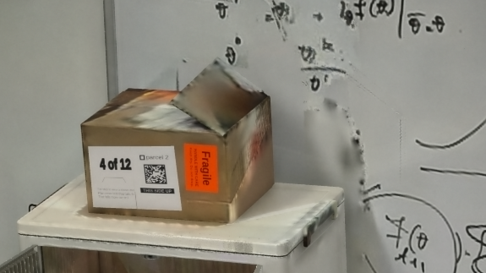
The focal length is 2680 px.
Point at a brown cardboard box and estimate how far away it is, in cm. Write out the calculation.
Pixel: (152, 141)
Opposite edges: (82, 147), (272, 138)
Size in the image = sqrt((272 - 82)^2 + (147 - 138)^2) = 190 px
Real size: about 32.1 cm
Depth = focal length * real size / size in the image = 2680 * 32.1 / 190 = 452.8 cm
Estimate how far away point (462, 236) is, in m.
4.396
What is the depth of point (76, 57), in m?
4.794
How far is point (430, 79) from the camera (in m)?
4.343
